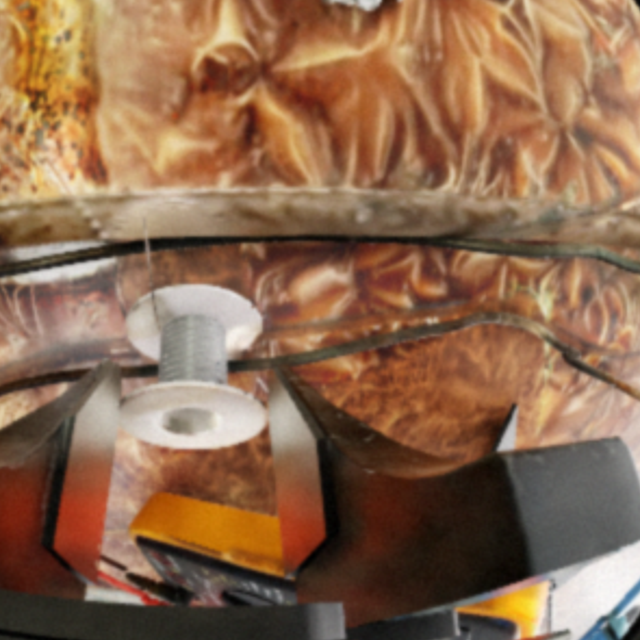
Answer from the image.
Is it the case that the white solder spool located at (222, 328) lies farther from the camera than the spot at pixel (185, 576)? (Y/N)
N
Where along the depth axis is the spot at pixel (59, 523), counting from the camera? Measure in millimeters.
74 millimeters
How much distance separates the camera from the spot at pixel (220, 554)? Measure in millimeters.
180 millimeters
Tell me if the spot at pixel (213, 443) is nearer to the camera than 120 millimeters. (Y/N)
N
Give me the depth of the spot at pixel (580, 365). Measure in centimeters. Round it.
23 centimeters
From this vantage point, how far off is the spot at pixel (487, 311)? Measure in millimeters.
204 millimeters
